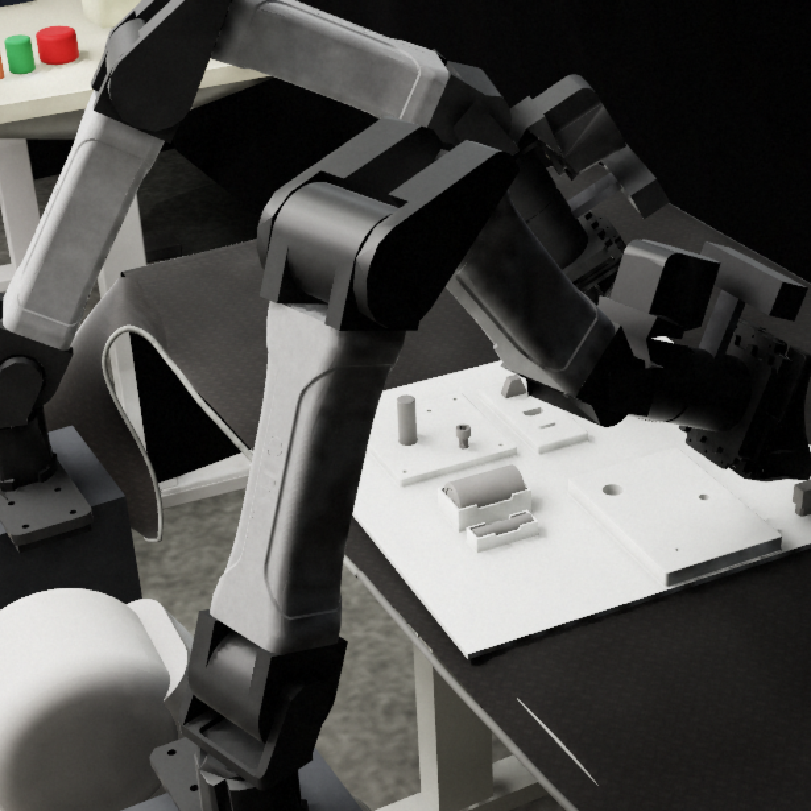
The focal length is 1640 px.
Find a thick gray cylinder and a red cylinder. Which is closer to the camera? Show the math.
Thick gray cylinder: at (470, 495), depth ≈ 130.5 cm
Red cylinder: at (56, 48), depth ≈ 245.8 cm
Compare the depths: 130.5 < 245.8
Answer: thick gray cylinder
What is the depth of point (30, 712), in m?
1.158
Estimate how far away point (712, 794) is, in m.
1.057
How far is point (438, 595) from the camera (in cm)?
124.0
